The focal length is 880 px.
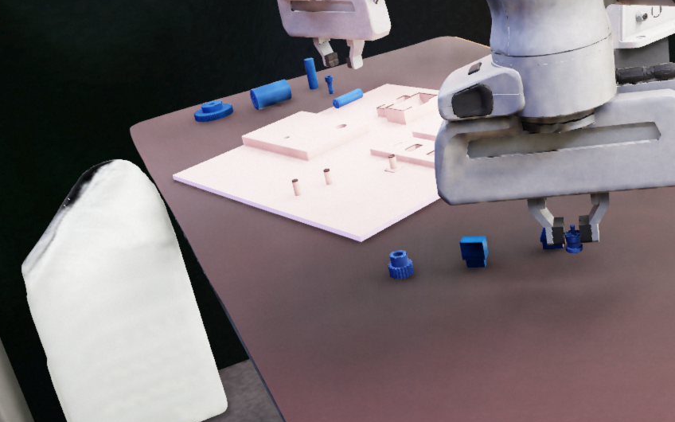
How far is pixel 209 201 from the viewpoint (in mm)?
1067

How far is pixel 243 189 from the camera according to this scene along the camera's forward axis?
1.061 m

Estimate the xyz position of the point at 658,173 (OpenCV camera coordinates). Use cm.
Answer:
(23.9, -2.7, 64.5)

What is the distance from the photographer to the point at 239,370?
2314 mm

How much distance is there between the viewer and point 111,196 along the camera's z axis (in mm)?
1952

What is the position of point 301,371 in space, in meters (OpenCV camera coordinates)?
(-0.028, 0.124, 0.686)

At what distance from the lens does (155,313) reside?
2037 mm

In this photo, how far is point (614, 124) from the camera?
0.638 metres

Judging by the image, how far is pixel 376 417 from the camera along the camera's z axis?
61.2cm

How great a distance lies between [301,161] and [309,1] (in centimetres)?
27.8

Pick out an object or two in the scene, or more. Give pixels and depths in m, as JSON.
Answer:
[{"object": "white block", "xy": [146, 329], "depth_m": 2.039}, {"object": "white task board", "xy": [388, 139], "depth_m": 1.095}, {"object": "blue large cylinder", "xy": [273, 89], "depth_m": 1.389}]

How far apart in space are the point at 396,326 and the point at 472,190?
0.417 feet

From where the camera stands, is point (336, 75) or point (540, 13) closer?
point (540, 13)

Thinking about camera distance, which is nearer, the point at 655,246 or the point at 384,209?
the point at 655,246

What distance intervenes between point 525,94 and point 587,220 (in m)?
0.132

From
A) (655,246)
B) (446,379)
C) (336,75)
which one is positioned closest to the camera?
(446,379)

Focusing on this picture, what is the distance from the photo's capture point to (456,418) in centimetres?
59.2

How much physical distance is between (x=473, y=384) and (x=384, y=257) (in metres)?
0.232
